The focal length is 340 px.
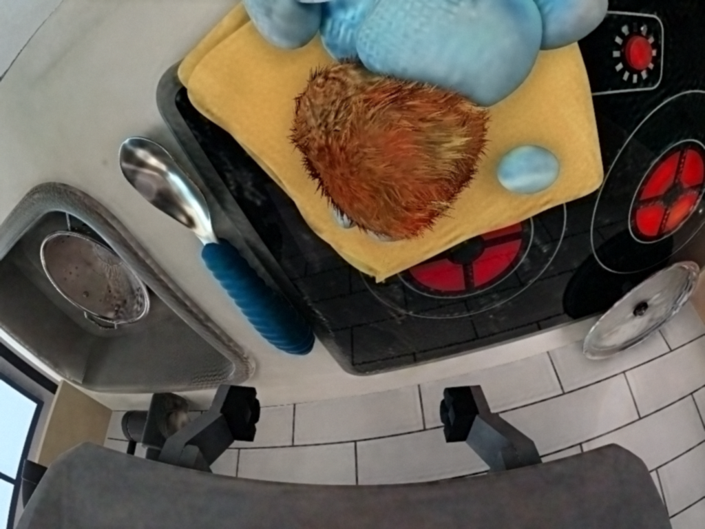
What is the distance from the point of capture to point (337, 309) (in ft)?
0.513

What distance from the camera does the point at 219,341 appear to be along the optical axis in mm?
175

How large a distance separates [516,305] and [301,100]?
0.145 m

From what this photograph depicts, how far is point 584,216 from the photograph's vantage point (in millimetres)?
119

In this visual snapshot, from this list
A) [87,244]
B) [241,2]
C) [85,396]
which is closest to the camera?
[241,2]

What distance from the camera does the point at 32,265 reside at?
0.223m

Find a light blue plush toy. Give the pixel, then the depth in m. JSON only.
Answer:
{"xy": [403, 109], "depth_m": 0.056}

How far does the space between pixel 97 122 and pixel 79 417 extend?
34.3 cm

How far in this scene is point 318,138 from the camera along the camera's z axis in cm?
6.7

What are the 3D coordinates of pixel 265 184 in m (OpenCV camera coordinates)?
(-0.029, -0.027, 0.108)

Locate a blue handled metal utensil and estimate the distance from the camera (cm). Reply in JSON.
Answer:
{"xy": [271, 310], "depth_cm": 13.6}

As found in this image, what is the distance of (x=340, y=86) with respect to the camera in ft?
0.210

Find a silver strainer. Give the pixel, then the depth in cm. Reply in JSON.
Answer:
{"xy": [100, 269], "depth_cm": 22.5}

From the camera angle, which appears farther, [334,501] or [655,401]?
[655,401]

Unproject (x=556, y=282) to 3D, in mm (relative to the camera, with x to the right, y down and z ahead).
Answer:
(103, 9, 149)

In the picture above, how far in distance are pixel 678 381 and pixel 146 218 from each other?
332 millimetres

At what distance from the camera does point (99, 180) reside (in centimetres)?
10.4

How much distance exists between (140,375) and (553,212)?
314 millimetres

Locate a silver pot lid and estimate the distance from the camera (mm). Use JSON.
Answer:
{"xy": [631, 327], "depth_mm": 169}

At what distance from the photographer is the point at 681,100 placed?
0.076m

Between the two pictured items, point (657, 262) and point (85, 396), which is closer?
point (657, 262)
